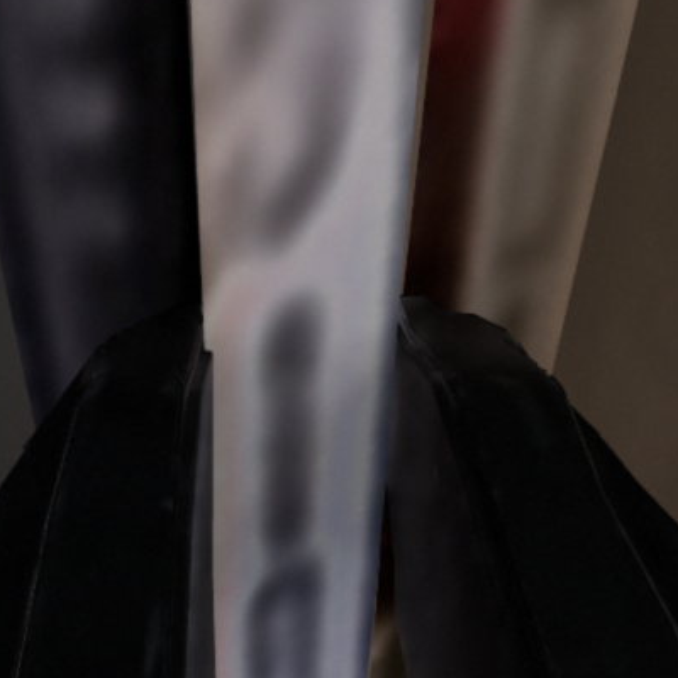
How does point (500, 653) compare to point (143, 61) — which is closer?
point (500, 653)

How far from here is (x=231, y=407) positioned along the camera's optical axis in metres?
0.073

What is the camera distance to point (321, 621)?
0.089m

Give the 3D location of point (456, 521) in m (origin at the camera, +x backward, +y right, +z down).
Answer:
(-0.055, 0.006, 0.010)

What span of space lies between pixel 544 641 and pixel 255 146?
0.034 meters

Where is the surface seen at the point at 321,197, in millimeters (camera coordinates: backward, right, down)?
(-63, -1, -10)

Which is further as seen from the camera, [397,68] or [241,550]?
[241,550]

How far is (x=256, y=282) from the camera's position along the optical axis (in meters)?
0.067

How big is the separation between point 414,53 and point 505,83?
26 mm

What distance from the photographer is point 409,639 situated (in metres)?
0.071

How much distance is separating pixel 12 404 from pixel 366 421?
0.151 m

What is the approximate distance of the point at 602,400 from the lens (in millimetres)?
117

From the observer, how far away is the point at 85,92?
7.5 centimetres

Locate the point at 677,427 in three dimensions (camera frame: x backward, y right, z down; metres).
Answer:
(-0.105, 0.036, 0.009)

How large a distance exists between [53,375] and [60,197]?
0.021 metres

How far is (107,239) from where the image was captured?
0.275ft

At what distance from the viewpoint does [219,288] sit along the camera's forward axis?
6.7 cm

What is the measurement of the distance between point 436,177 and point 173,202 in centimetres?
2.4

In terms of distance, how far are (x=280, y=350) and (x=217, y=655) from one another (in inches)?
1.39

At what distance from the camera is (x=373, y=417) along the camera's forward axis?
0.247 feet
